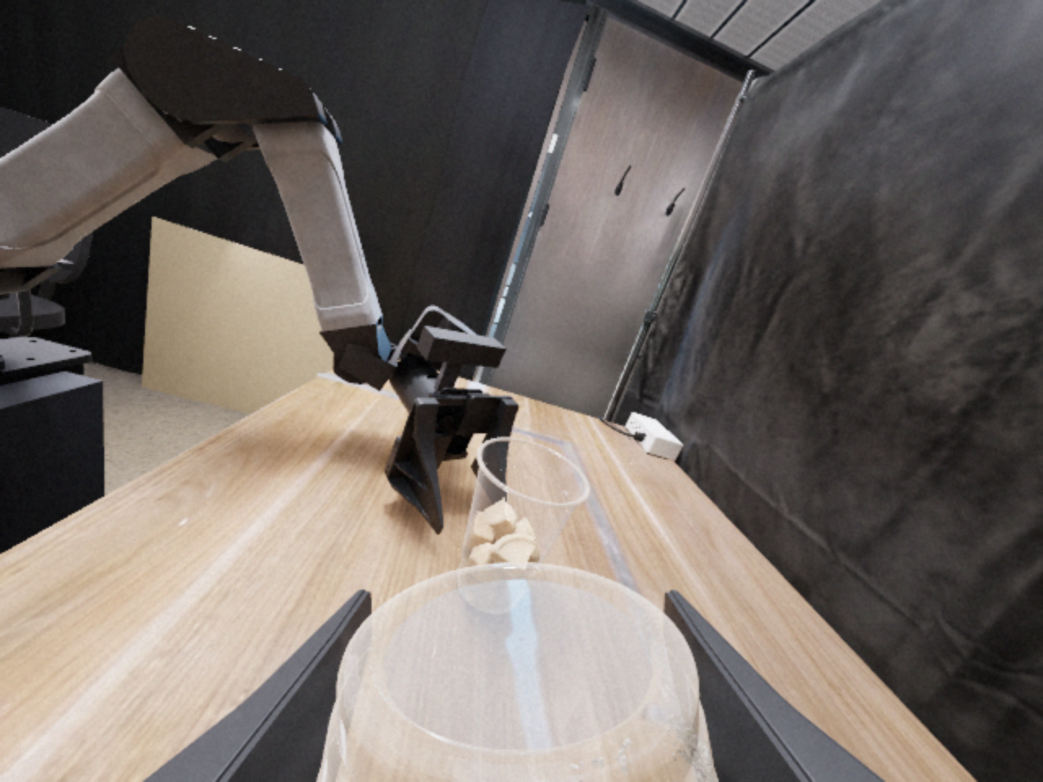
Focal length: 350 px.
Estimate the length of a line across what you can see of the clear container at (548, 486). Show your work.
Actual size ≈ 7.7 cm
Edges: (472, 500), (572, 516)
Size in the image = √((572 - 472)² + (516 - 500)²) = 101 px
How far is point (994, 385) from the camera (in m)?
0.353
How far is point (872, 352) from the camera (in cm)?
45.6
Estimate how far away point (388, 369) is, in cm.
39.0
